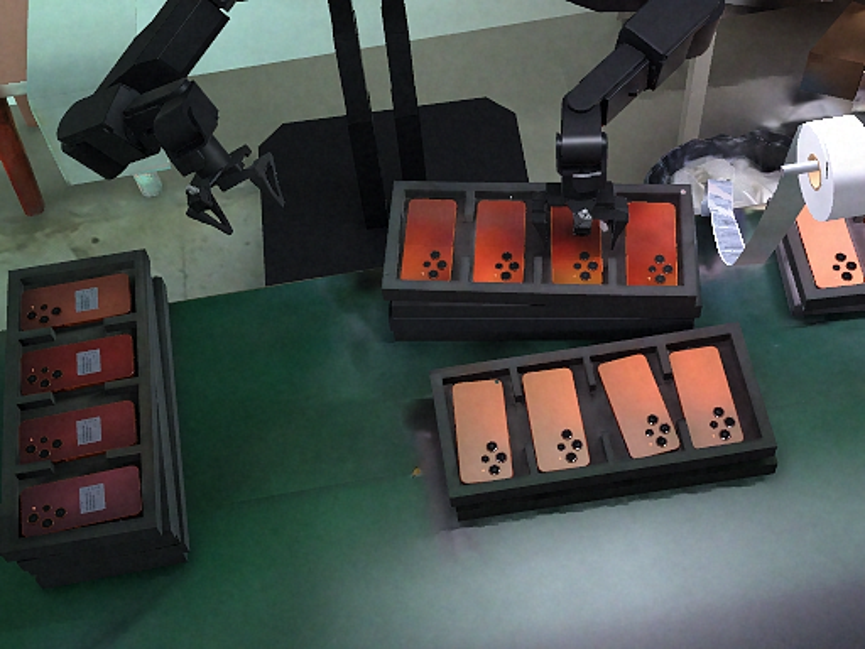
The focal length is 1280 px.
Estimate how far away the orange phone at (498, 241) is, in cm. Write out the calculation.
Actual size ≈ 7.7 cm
Edges: (475, 241), (523, 241)
Size in pixels = 523 - 475 = 48 px
Depth = focal length * actual size / size in pixels = 1280 * 7.7 / 48 = 205.3 cm
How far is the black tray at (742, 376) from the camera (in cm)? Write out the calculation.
Actual size ≈ 48.8 cm
Edges: (439, 438), (760, 388)
Size in pixels = sqrt((760 - 439)^2 + (438 - 388)^2) = 325 px
Depth = focal length * actual size / size in pixels = 1280 * 48.8 / 325 = 192.2 cm
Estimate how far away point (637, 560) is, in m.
1.867
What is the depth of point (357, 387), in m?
2.052
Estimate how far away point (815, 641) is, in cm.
178.5
